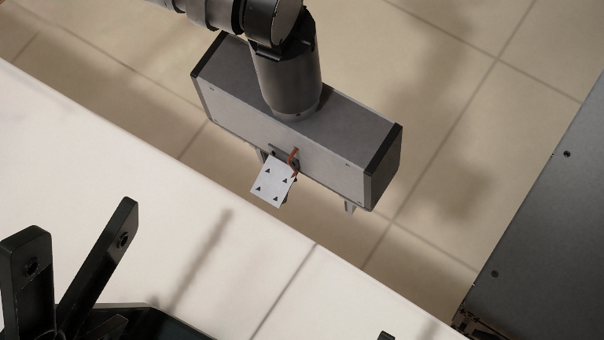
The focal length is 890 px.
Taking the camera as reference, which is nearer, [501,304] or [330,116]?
[330,116]

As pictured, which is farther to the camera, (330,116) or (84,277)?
(330,116)

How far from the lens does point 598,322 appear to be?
114.9 centimetres

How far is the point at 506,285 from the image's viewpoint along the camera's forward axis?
117.0cm

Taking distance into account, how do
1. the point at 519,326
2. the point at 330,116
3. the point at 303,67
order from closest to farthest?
1. the point at 303,67
2. the point at 330,116
3. the point at 519,326

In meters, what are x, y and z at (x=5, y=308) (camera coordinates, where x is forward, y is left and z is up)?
(0.492, 0.164, -0.076)

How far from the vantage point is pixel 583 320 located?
1.150 meters

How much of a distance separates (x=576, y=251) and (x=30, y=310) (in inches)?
33.31

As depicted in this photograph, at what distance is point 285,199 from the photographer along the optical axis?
704 millimetres

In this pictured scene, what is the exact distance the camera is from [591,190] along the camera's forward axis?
122.2 cm

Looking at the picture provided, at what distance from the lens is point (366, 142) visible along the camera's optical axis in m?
0.615

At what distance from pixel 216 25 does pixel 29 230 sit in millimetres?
154

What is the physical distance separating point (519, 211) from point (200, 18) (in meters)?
0.804

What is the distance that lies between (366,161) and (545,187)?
0.680m

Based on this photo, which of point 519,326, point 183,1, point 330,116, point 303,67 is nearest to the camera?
point 183,1

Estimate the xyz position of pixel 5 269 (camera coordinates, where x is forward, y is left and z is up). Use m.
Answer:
(0.466, 0.155, -0.052)

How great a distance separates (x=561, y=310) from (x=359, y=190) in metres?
0.609

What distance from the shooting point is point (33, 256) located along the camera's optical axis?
1.576 ft

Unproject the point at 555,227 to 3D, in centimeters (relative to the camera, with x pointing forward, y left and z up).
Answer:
(120.1, -34.2, -7.7)

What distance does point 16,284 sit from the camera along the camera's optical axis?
1.562 feet

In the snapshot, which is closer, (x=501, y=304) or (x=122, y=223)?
(x=122, y=223)

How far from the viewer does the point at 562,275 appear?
3.854 ft

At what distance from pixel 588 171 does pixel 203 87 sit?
0.749 metres
